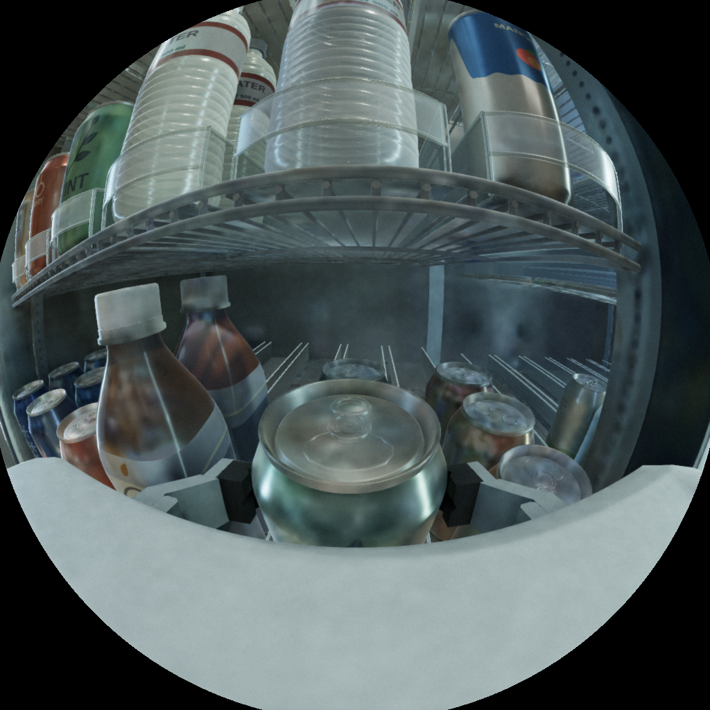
**The spot at pixel [76, 295] or the green can near [342, 448]: which one is nearer the camera?**
The green can near [342, 448].

**Is the spot at pixel [89, 306] nearer the camera than the spot at pixel [222, 555], or is it the reverse?**
The spot at pixel [222, 555].

**Find the depth of the spot at pixel [462, 530]. Roughly is fine.**
0.10 metres.

**The spot at pixel [509, 439] or the spot at pixel [573, 429], which one's closer?**
The spot at pixel [509, 439].

**Give me the range from the camera to the spot at pixel [216, 333]. Roughly is fine.**
0.13 metres.

**How far is the green can near [342, 448] located from the spot at pixel [509, 439]? Roughly is fine.**
0.11 metres.

